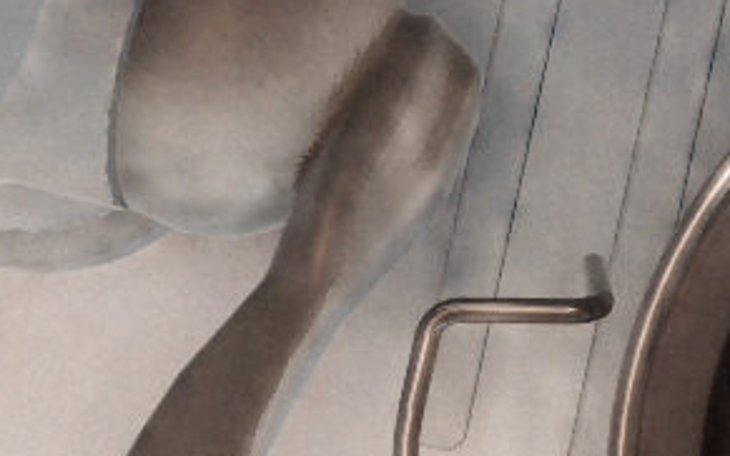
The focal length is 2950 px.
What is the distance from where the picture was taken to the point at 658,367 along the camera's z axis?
262mm

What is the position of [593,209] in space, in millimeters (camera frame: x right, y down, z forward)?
(25, -2, 325)

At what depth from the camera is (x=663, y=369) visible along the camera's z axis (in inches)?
10.48

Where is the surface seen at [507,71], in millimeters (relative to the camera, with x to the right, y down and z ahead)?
(16, -17, 327)

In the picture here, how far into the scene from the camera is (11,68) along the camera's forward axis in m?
0.28

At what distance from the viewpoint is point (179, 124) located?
277 mm

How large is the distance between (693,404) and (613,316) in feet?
0.08

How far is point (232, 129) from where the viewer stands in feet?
0.91

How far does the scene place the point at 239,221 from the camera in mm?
286

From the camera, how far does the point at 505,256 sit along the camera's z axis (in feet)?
1.07

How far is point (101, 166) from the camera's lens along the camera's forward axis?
11.06 inches

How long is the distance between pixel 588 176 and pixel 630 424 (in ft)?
0.24

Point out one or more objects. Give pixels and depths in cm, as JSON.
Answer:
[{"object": "tap lever", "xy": [272, 129], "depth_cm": 27.8}]
